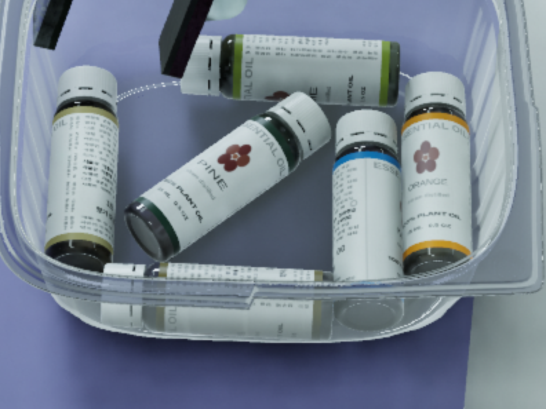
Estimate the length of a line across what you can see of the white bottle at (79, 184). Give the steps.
Real size ≈ 2.4 cm
Edges: (48, 183), (115, 187)
Size in the image = √((115 - 48)² + (187 - 183)²) = 67 px
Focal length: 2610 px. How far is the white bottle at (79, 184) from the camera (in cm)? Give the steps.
Depth = focal length · real size / size in the image = 2610 · 2.4 / 67 = 93.5 cm
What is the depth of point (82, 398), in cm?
88.3
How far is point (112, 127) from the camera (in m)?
0.921
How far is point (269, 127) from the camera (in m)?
0.912
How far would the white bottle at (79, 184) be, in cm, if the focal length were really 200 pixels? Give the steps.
Depth = focal length · real size / size in the image = 200 · 2.4 / 67 = 7.2 cm
